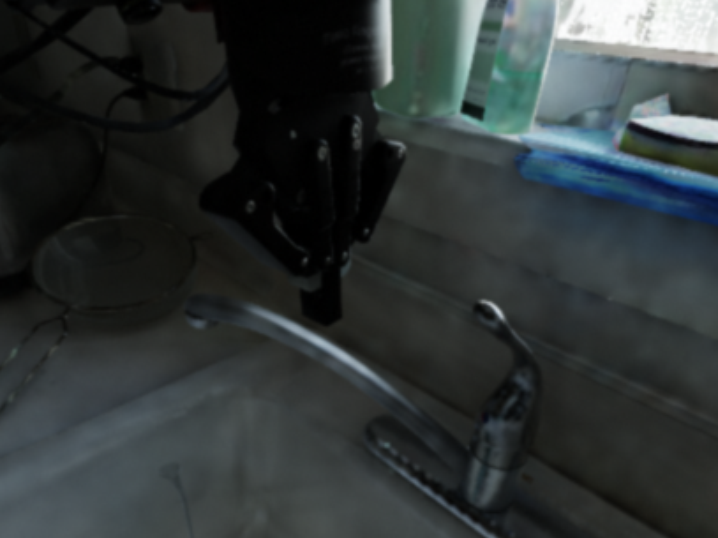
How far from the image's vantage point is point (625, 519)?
1.219 feet

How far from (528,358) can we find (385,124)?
0.896 ft

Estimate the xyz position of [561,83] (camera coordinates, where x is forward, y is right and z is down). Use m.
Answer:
(0.481, 0.180, -0.154)

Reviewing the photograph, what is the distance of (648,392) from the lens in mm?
402

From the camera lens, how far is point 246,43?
21.6cm

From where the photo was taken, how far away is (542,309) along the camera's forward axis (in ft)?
1.505

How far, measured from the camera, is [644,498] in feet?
1.308

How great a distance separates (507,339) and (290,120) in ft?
0.536

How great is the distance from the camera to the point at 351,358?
1.187ft

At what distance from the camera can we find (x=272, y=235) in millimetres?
237

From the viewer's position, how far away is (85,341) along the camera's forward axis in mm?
577

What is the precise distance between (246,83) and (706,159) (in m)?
0.292

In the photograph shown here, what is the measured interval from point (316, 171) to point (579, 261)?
0.255 metres

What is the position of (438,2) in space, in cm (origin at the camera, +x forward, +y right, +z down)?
(42.5, 6.1, -19.2)

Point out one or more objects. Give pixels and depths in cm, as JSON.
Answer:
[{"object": "blue cloth", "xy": [643, 184], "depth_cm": 33.0}, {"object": "round wire sieve", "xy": [94, 260], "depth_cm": 68.9}]
